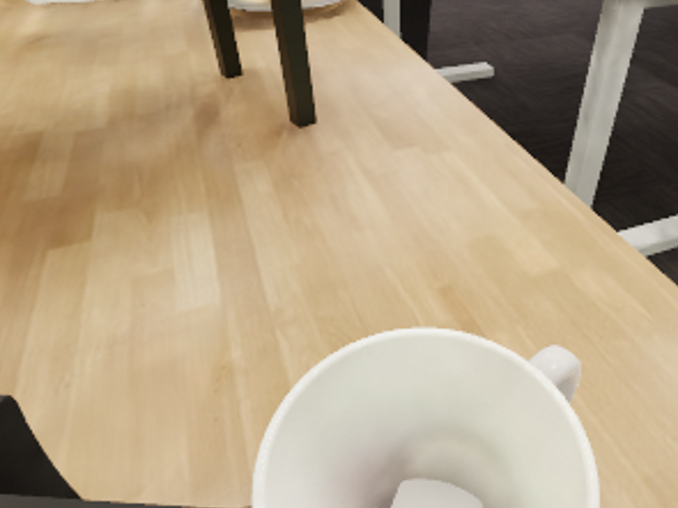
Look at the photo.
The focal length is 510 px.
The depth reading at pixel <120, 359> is 325 millimeters.
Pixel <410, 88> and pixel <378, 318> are 352 millimeters apart.
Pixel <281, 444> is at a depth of 124 millimeters.
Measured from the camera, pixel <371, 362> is 141 millimeters away.
